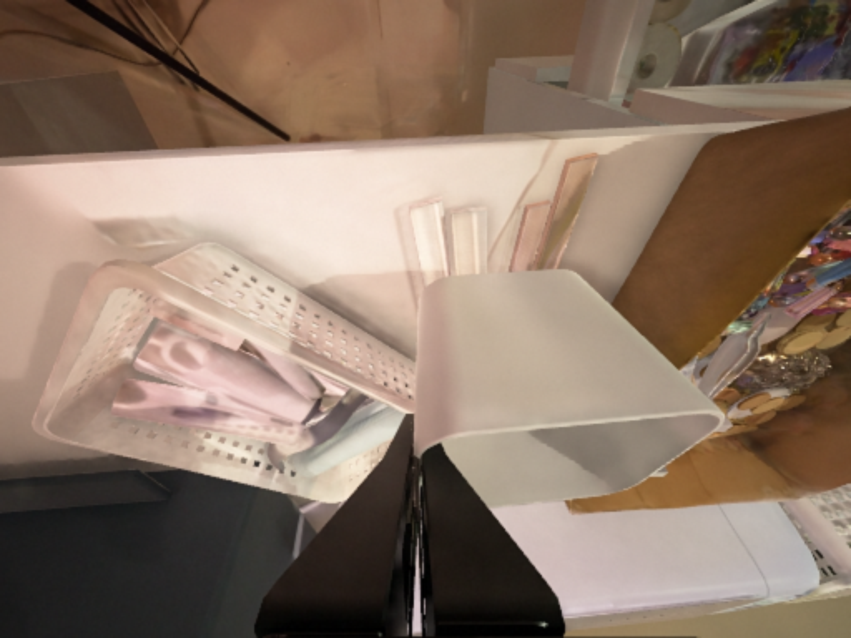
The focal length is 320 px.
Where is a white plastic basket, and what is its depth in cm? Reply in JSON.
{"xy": [123, 296], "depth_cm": 14.3}
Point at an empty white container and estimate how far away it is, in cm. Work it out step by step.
Location: (549, 364)
Edge pixels: (415, 395), (686, 378)
Apparent size = sqrt((686 - 415)^2 + (395 - 378)^2) = 272 px
Physical size: about 8.3 cm
Depth = focal length * physical size / apparent size = 320 * 8.3 / 272 = 9.8 cm
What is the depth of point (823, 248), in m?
0.197
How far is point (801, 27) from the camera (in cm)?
33.6
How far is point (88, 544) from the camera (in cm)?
29.9
